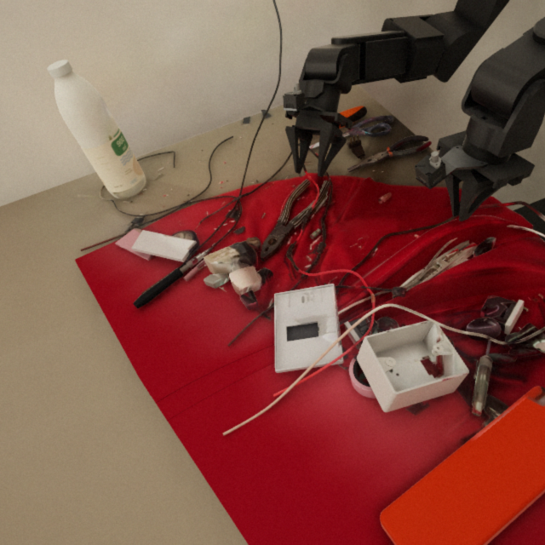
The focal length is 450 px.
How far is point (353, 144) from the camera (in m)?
0.908
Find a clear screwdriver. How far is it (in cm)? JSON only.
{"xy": [482, 369], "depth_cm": 53.4}
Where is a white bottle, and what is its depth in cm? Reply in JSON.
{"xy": [69, 95], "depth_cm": 83.3}
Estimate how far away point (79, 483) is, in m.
0.564
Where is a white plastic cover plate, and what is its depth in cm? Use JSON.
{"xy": [315, 300], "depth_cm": 64.7}
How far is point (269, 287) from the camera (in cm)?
71.3
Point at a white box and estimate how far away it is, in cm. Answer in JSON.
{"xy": [398, 387], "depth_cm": 53.2}
